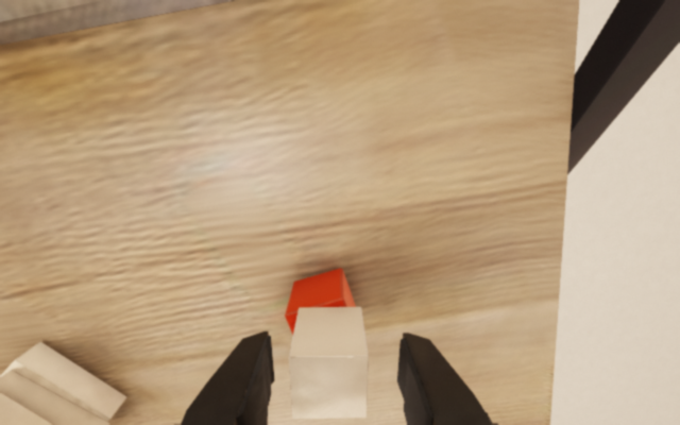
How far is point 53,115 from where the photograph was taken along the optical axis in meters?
0.13

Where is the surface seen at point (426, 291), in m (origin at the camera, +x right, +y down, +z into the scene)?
(0.050, 0.046, 0.164)

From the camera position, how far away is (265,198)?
147mm

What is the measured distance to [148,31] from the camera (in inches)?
4.92

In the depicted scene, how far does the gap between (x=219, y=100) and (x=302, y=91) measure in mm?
39

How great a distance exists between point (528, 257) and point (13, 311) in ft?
0.98

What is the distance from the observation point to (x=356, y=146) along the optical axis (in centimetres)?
14.0

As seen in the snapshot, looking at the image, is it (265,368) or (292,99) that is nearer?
(265,368)

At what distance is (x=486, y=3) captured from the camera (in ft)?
0.41

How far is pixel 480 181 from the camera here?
146mm

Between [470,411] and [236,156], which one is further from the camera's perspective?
[236,156]

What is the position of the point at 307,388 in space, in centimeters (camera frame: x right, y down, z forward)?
(-1.2, 6.6, 10.6)

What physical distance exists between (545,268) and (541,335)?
46mm

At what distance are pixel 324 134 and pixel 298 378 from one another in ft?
0.35

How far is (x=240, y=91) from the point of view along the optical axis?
132 mm

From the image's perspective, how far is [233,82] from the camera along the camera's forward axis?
0.13 metres

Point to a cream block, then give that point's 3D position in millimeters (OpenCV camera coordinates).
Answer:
[333,332], at (-3, 48, 114)

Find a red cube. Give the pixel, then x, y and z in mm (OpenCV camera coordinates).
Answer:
[313,289], at (-13, 40, 145)
